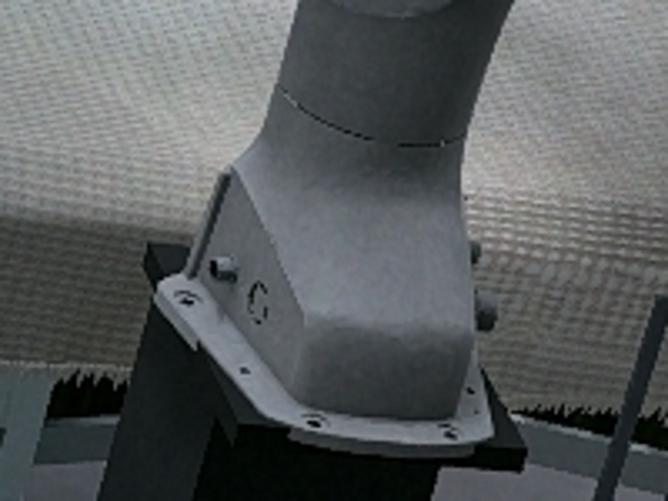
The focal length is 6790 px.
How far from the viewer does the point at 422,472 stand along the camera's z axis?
12.515 ft

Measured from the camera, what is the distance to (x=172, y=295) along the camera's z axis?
3.786 metres

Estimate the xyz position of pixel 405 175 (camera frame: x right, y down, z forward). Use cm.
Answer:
(3.9, -4.1, 373.1)

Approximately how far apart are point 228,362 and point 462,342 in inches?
5.09

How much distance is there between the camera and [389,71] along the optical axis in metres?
3.701

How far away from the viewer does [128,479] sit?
388.5cm

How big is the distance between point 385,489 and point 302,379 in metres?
0.138

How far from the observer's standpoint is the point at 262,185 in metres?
3.752

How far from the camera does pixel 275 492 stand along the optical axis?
3.794m

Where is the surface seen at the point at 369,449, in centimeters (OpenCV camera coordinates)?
(1.9, 10.8, 369.6)

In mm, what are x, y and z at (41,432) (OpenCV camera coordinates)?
(-212, 132, 4923)

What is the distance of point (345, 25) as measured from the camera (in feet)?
12.137

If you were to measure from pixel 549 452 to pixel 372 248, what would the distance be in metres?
1.437

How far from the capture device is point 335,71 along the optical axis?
371.0cm

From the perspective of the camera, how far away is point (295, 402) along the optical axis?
3706 mm

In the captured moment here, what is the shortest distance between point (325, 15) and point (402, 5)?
48mm

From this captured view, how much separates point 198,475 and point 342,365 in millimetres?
128
